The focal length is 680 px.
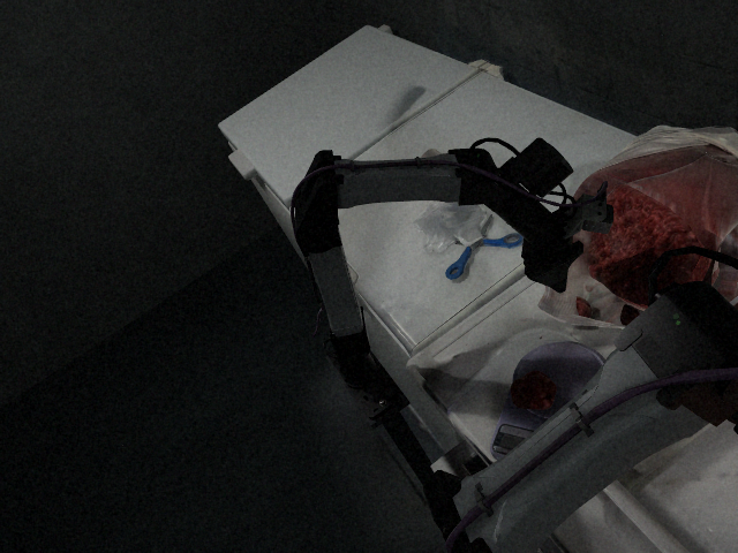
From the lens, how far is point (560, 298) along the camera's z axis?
3.803 ft

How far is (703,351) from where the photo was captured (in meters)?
0.424

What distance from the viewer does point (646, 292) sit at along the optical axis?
108.4 centimetres

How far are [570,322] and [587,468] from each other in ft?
2.186

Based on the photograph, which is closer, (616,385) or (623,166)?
(616,385)

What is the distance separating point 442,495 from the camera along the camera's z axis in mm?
527

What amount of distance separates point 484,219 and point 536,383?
21.54 inches

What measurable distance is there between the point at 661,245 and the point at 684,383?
0.729 meters

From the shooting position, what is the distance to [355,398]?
4.108ft

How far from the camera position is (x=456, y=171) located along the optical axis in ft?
3.168

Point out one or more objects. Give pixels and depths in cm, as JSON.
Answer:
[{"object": "crumpled translucent plastic bag", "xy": [432, 220], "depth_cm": 150.5}, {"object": "blue handled scissors", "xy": [501, 241], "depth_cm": 143.8}]

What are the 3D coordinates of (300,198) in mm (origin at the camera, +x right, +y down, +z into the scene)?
(-104, -118, 1031)

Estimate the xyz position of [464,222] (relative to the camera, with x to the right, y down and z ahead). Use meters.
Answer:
(0.210, -0.118, 1.503)

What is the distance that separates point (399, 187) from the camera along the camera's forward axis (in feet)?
3.210

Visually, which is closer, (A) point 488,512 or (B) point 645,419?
(B) point 645,419

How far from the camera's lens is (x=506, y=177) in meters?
1.009

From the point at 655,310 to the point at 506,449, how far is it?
0.635 m
